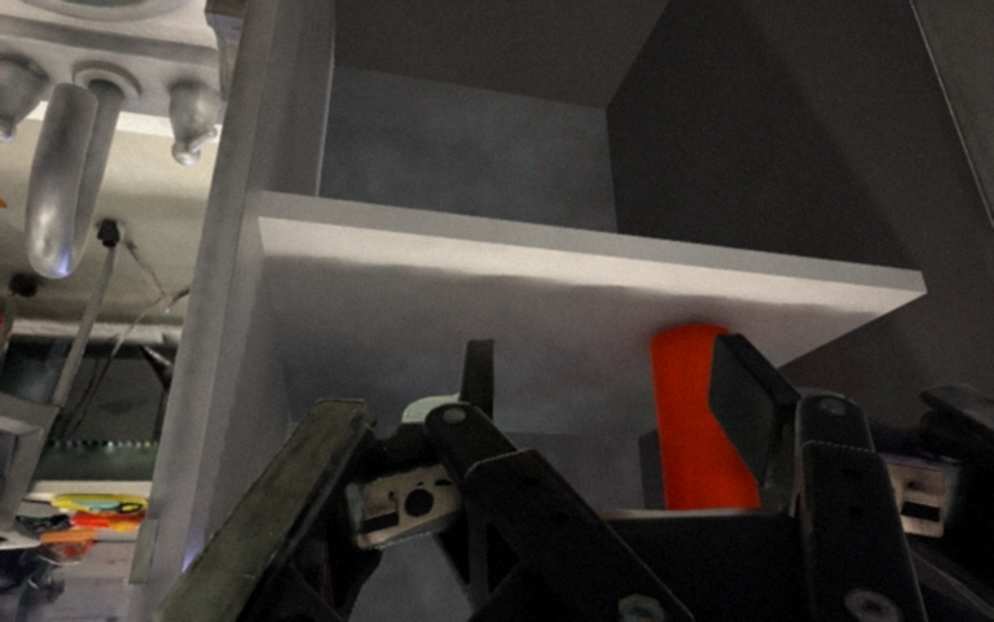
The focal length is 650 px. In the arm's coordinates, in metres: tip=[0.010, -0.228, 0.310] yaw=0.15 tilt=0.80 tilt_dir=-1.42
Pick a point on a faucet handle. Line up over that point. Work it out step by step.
Faucet handle: at (197, 126)
Spot straight below the gripper: above the image
Gap right in the image: about -0.213 m
Gap up in the image: about -0.165 m
Image right, in the arm's axes = (cos(yaw), sin(yaw)) = (cos(0.15), sin(0.15)) = (0.989, 0.149)
Image up, in the arm's axes = (-sin(yaw), cos(yaw)) = (-0.149, 0.989)
Move = gap right * image right + gap up * image up = -0.213 * (0.989, 0.149) + (-0.165) * (-0.149, 0.989) = (-0.186, -0.195) m
Goal = tip + move = (0.010, -0.228) + (-0.186, -0.195) = (-0.176, -0.423) m
Length of the move = sqrt((-0.186)^2 + (-0.195)^2) = 0.269 m
Lined up before moving (within 0.02 m)? 0.269 >= 0.02, so no
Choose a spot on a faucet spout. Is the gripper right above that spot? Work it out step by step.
Faucet spout: at (52, 228)
Spot straight below the gripper: above the image
Gap right in the image: about -0.233 m
Gap up in the image: about -0.099 m
Image right, in the arm's axes = (cos(yaw), sin(yaw)) = (cos(0.15), sin(0.15)) = (0.989, 0.149)
Image up, in the arm's axes = (-sin(yaw), cos(yaw)) = (-0.149, 0.989)
Move = gap right * image right + gap up * image up = -0.233 * (0.989, 0.149) + (-0.099) * (-0.149, 0.989) = (-0.216, -0.133) m
Goal = tip + move = (0.010, -0.228) + (-0.216, -0.133) = (-0.206, -0.361) m
Length of the move = sqrt((-0.216)^2 + (-0.133)^2) = 0.254 m
Lined up (within 0.02 m)? 0.254 >= 0.02, so no
